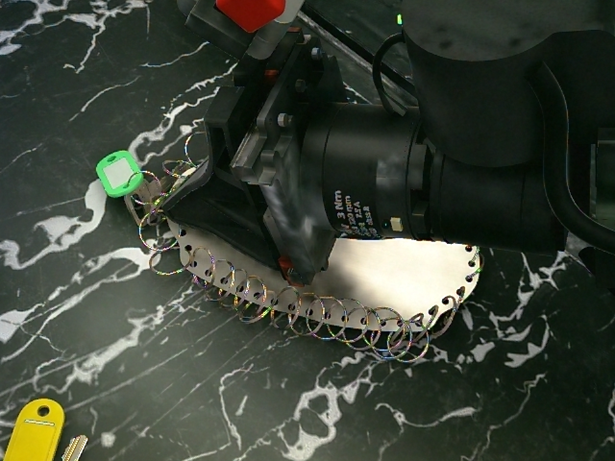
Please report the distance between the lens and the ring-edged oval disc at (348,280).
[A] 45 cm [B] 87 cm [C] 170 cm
[A]

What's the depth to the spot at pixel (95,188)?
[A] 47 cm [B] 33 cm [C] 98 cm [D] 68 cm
[A]

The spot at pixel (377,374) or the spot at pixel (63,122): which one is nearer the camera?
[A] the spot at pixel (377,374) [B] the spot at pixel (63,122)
[A]

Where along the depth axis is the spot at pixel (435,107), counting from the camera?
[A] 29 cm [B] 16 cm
[A]

